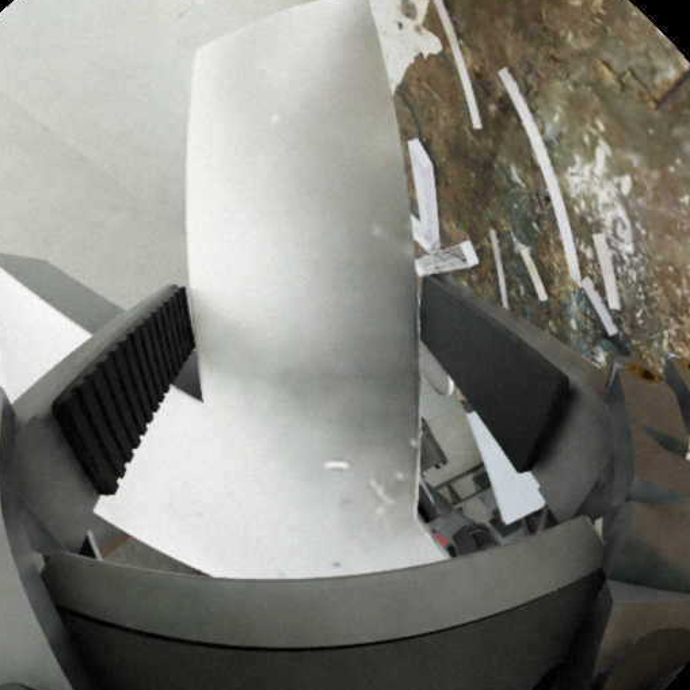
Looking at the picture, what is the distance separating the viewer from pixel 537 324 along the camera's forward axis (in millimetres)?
432

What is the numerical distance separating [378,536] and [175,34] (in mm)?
759

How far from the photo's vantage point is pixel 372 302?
0.099 m

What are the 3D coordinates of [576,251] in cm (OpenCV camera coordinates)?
(25.6, -10.5, 28.8)

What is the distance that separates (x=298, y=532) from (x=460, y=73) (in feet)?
1.527

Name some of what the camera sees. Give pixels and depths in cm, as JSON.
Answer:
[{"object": "long strip", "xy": [450, 27], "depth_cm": 23.7}, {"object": "short strip", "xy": [605, 256], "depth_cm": 24.6}]

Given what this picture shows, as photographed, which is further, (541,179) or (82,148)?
(82,148)

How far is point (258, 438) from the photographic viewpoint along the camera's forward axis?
0.098 meters

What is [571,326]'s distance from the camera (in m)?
0.352

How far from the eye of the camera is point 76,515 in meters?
0.034

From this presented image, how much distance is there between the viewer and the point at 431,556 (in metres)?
0.112

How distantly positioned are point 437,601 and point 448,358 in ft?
0.234

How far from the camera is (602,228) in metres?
0.236

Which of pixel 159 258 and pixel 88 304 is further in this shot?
pixel 159 258

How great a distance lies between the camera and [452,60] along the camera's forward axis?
0.283 m

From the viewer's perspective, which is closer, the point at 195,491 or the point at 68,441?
the point at 68,441

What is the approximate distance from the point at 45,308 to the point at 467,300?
13.8cm

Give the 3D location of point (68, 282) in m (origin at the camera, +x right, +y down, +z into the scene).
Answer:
(-0.134, -0.033, 0.117)
